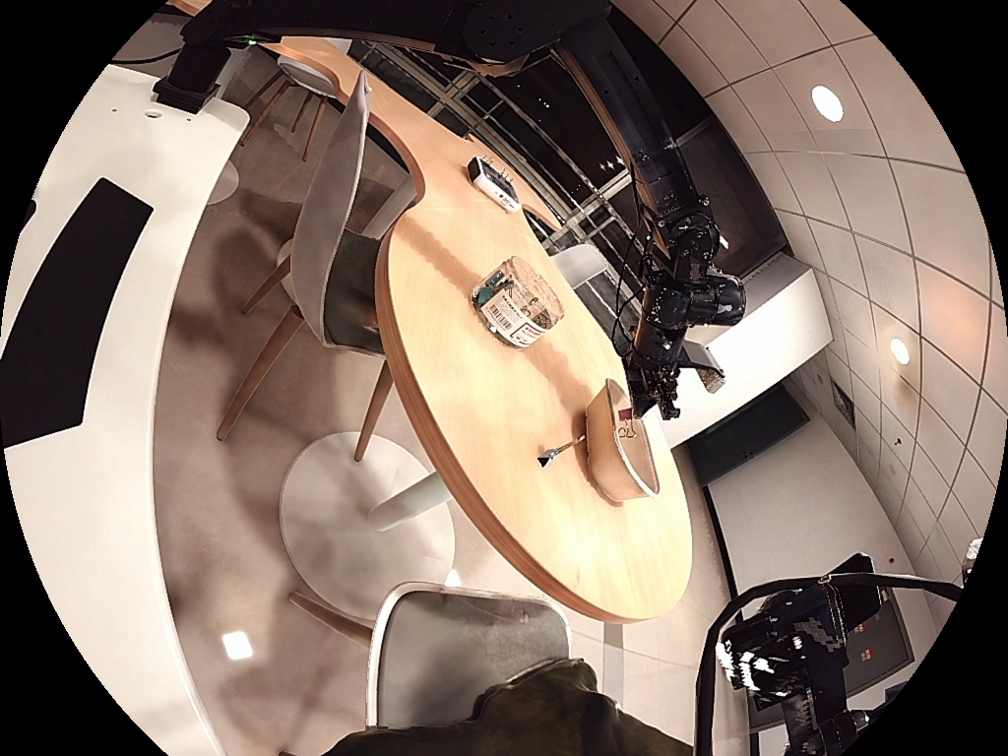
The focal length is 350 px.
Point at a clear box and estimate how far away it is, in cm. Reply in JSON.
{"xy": [501, 296], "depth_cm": 37.6}
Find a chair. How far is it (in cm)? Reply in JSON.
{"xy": [472, 649], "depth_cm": 42.9}
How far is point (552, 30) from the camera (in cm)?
15.8
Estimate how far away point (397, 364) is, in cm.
27.3
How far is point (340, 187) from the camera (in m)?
0.421
